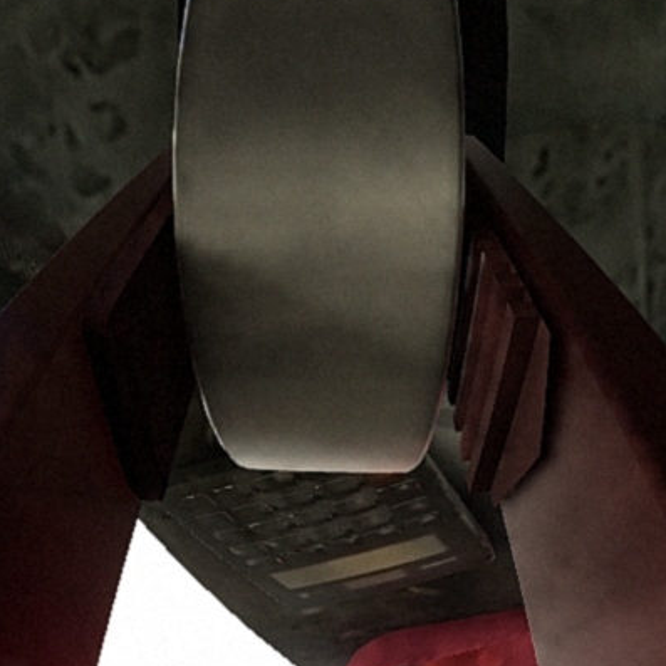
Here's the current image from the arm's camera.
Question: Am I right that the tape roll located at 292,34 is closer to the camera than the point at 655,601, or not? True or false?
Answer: false

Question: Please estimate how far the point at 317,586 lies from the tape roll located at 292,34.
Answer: Around 30.3 cm, point to point.

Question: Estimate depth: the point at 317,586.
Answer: Roughly 29.3 cm from the viewpoint.

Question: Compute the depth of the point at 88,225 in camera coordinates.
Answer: Estimated at 4.6 cm.

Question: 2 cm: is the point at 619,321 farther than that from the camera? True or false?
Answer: true

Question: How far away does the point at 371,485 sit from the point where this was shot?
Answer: 23.4 cm from the camera.

